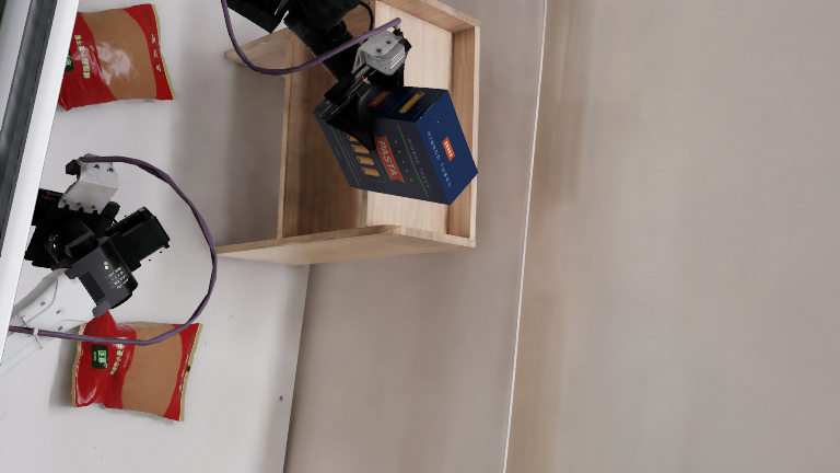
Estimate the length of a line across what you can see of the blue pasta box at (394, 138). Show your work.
Physical span ≈ 17.1 cm
Edges: (374, 84), (417, 199)
Span in pixels = √((417 − 374)² + (199 − 84)²) = 123 px
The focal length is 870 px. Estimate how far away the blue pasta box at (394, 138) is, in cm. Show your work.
Distance from the camera = focal length × physical span / span in pixels = 870 × 17.1 / 123 = 121.0 cm
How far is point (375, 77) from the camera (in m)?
1.216
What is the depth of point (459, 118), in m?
1.495
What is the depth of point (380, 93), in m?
1.194
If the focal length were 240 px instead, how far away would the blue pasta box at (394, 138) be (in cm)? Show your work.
Distance from the camera = focal length × physical span / span in pixels = 240 × 17.1 / 123 = 33.4 cm
